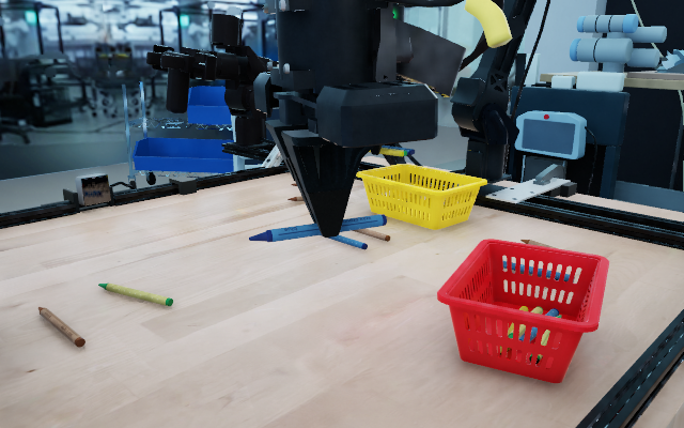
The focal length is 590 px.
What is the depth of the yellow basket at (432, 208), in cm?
84.0
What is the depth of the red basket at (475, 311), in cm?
40.7
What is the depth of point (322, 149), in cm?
34.5
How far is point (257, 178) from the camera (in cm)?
107.4
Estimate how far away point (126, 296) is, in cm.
57.4
